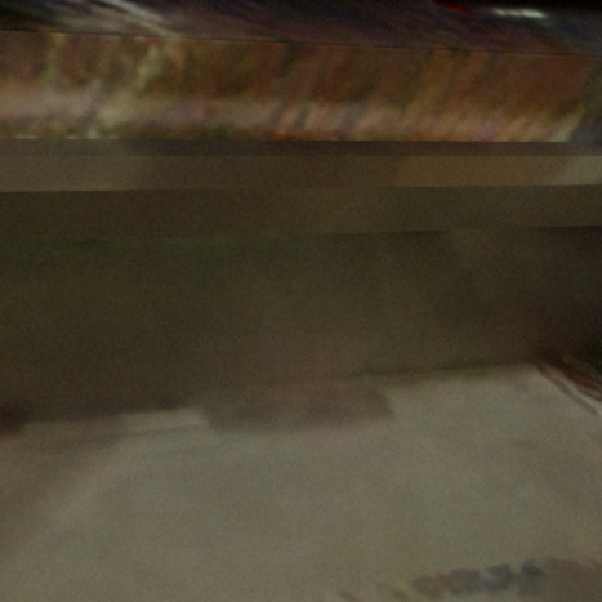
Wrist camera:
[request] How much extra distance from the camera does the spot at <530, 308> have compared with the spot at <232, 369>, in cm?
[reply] 15.2 centimetres.
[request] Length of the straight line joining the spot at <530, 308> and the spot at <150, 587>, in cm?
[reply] 51.9 centimetres.
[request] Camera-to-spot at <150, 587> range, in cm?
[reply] 67.0 centimetres.
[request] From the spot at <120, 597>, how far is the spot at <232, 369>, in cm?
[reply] 23.9 centimetres.
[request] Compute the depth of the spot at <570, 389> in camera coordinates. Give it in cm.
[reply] 91.0 centimetres.
